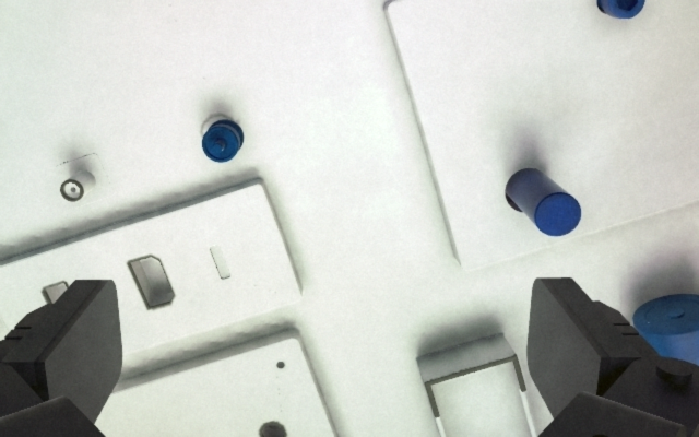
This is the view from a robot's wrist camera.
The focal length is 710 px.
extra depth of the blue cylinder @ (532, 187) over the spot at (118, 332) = 0.10 meters
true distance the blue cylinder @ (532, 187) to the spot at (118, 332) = 0.16 meters
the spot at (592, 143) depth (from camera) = 0.27 meters
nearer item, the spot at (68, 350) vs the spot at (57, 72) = the spot at (68, 350)
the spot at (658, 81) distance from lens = 0.26 meters
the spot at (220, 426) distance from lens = 0.30 meters
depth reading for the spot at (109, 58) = 0.26 meters
